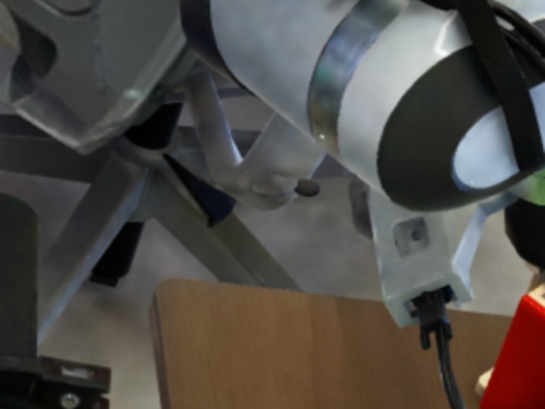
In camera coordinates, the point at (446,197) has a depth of 1.23 m.
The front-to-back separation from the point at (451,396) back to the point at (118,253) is 1.36 m.
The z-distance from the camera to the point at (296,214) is 2.87 m.
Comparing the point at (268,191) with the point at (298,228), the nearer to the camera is the point at (268,191).
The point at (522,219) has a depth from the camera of 1.36 m.
